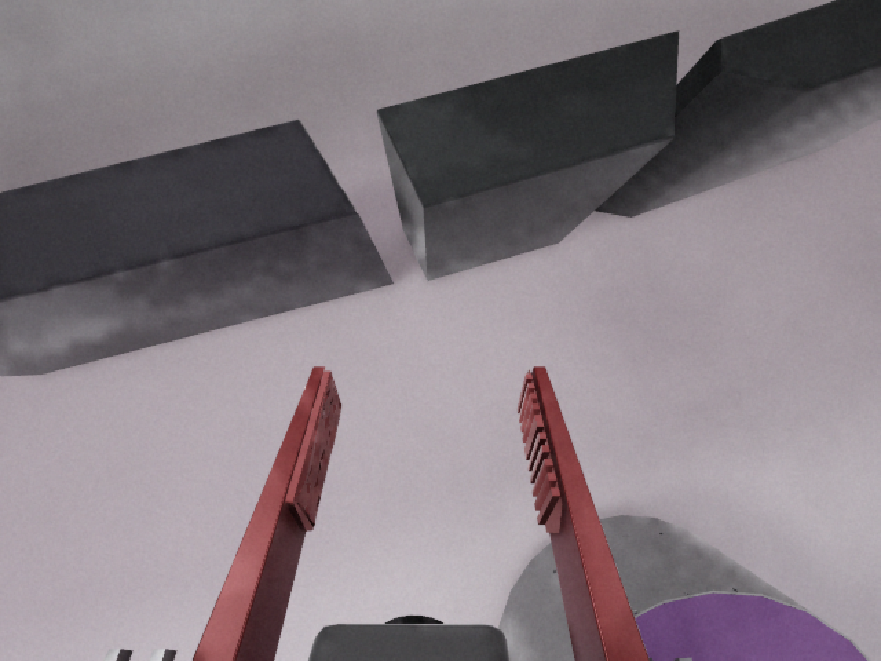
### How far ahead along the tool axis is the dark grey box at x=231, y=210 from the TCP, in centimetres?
I'd say 32.1 cm.

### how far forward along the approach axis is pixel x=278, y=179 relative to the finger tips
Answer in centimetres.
Still 34.9 cm.

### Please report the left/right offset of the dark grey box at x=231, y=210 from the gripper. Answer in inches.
Estimate: 9.3 in to the left.

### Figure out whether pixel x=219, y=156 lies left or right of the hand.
I'm going with left.

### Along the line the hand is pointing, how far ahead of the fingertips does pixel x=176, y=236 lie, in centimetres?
29.7 cm or so.

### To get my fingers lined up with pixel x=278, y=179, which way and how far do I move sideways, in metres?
Close to 0.184 m to the left.

